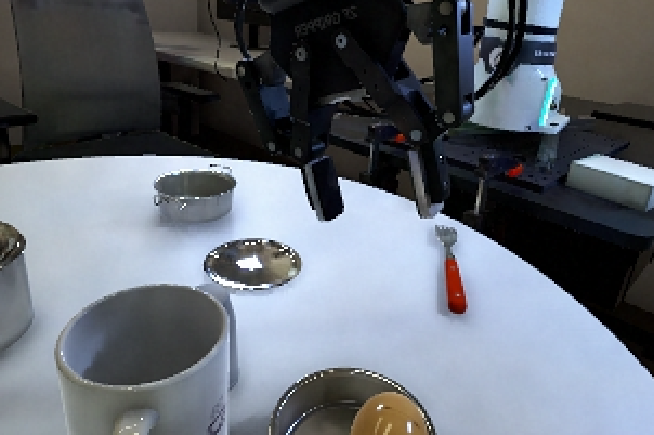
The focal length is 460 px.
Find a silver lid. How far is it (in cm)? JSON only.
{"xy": [252, 273], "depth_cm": 45.7}
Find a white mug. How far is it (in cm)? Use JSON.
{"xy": [152, 390], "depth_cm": 20.1}
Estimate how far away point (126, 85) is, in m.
1.542
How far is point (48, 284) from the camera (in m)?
0.419
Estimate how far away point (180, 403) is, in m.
0.212
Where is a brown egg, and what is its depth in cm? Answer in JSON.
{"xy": [397, 420], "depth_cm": 25.4}
